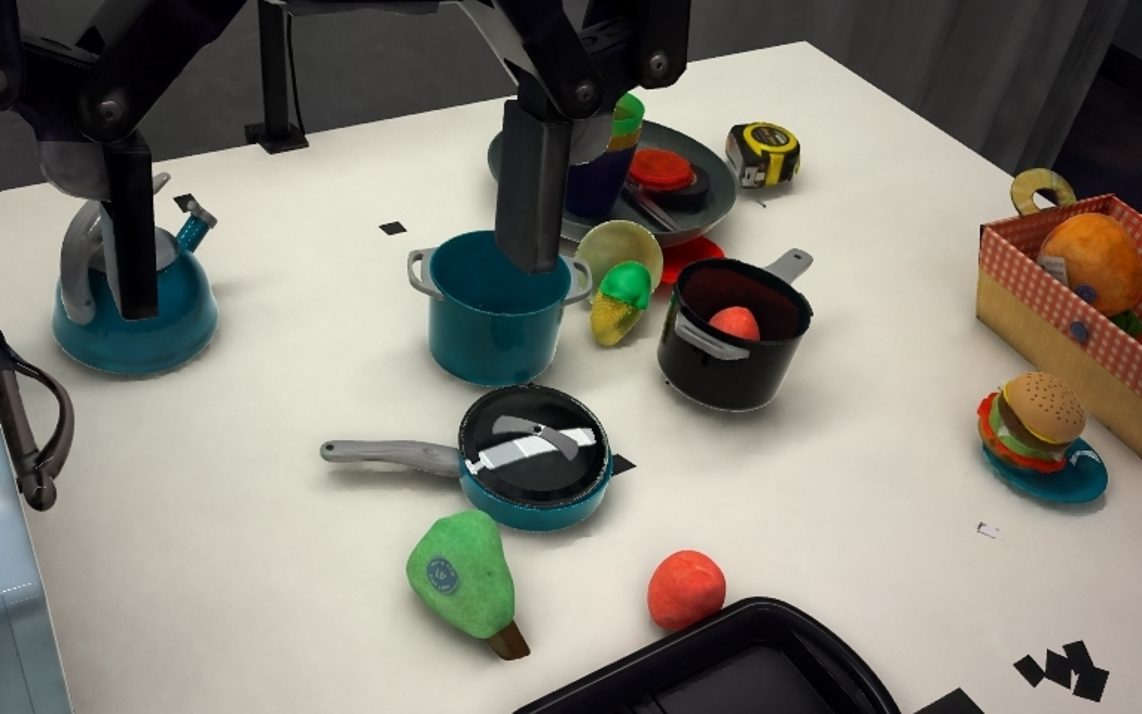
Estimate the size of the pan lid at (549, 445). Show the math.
Physical span ~ 11.3 cm
Edge pixels: (457, 445), (609, 445)
Span in the image = 609 - 457 = 152 px
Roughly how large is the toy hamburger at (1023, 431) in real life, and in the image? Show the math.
Physical span ~ 8.0 cm
Edge pixels: (1006, 463), (1053, 376)
Span in the image = sqrt((1053 - 1006)**2 + (463 - 376)**2) = 99 px
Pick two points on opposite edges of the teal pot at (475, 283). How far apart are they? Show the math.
Physical span ~ 12.5 cm
Edge pixels: (410, 284), (559, 331)
Span in the image = sqrt((559 - 410)**2 + (331 - 284)**2) = 156 px
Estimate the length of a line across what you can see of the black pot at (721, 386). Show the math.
Physical span ~ 10.8 cm
Edge pixels: (669, 306), (802, 340)
Span in the image = sqrt((802 - 669)**2 + (340 - 306)**2) = 137 px
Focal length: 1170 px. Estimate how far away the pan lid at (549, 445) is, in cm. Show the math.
Depth = focal length * physical span / span in the image = 1170 * 11.3 / 152 = 87.0 cm
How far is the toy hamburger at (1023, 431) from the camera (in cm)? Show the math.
Depth = focal length * physical span / span in the image = 1170 * 8.0 / 99 = 94.5 cm
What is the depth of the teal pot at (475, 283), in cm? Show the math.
Depth = focal length * physical span / span in the image = 1170 * 12.5 / 156 = 93.8 cm
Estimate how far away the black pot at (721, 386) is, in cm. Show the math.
Depth = focal length * physical span / span in the image = 1170 * 10.8 / 137 = 92.2 cm
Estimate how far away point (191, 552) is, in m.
0.779
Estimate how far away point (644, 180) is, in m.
1.155
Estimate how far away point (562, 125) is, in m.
0.259
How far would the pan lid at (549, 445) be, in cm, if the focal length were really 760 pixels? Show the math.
Depth = focal length * physical span / span in the image = 760 * 11.3 / 152 = 56.5 cm
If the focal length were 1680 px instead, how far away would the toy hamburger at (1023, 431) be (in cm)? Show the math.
Depth = focal length * physical span / span in the image = 1680 * 8.0 / 99 = 135.8 cm
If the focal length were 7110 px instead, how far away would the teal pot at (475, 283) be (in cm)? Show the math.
Depth = focal length * physical span / span in the image = 7110 * 12.5 / 156 = 569.7 cm
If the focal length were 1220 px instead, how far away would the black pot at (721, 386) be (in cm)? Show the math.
Depth = focal length * physical span / span in the image = 1220 * 10.8 / 137 = 96.2 cm
